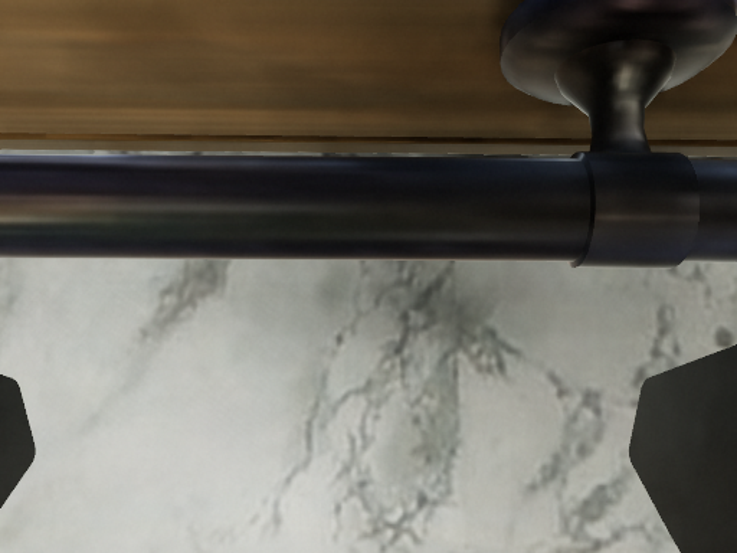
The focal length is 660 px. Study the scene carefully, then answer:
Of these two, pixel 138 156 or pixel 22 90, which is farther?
pixel 22 90

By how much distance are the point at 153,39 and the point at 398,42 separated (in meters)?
0.06

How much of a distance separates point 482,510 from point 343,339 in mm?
70

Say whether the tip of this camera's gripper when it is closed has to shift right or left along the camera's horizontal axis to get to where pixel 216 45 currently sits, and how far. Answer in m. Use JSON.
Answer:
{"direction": "left", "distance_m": 0.032}

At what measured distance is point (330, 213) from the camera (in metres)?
0.13

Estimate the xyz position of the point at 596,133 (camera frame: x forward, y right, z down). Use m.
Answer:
(0.145, 0.050, -0.032)

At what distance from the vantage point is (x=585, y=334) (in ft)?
0.72

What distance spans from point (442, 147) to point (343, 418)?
9.6 cm

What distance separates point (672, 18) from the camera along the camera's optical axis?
0.13m

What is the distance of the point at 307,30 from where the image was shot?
0.15 m

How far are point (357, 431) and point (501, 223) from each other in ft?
0.34

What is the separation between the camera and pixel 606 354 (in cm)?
21.7

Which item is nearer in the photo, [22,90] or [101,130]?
[22,90]

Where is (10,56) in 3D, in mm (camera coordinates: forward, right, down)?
(165, -90, -55)

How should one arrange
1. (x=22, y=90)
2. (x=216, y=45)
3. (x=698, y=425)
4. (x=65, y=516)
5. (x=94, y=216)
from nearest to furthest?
(x=698, y=425), (x=94, y=216), (x=216, y=45), (x=22, y=90), (x=65, y=516)

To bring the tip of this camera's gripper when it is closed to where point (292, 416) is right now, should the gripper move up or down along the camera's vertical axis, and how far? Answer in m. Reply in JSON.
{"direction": "down", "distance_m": 0.029}

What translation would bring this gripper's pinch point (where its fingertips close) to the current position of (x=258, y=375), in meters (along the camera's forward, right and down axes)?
(0.135, -0.032, 0.015)

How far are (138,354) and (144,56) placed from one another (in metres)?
0.10

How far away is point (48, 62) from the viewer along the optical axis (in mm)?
168

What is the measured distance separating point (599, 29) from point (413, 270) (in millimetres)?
105

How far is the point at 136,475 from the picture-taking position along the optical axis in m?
0.21

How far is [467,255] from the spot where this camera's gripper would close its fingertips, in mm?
67

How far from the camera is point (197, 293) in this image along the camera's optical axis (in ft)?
0.72

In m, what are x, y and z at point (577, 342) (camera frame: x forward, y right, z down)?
(0.218, 0.070, 0.022)

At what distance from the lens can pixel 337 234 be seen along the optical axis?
134 millimetres

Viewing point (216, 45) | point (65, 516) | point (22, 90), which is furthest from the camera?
point (65, 516)
